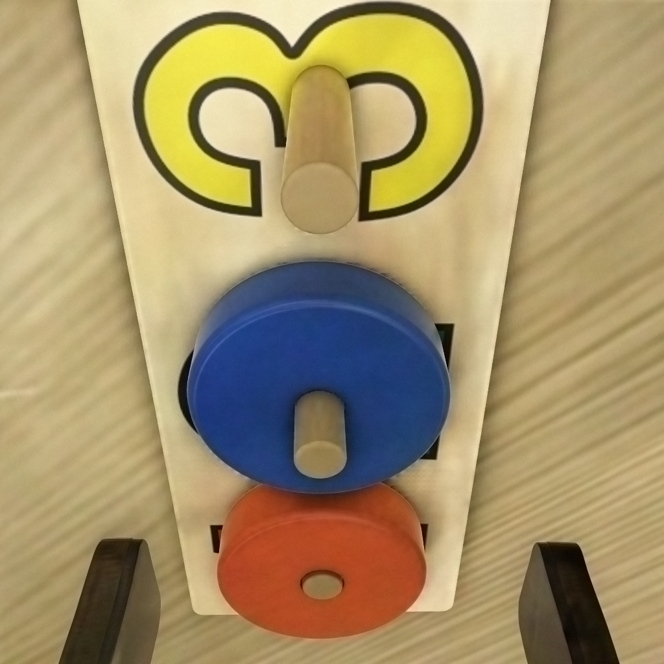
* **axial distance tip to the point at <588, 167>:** 2 centimetres
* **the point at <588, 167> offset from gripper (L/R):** right: 4 centimetres
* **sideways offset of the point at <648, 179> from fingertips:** right: 5 centimetres
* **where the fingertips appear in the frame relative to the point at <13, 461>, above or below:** below
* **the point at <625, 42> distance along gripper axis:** 2 centimetres
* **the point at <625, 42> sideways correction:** right: 4 centimetres
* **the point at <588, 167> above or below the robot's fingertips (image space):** above
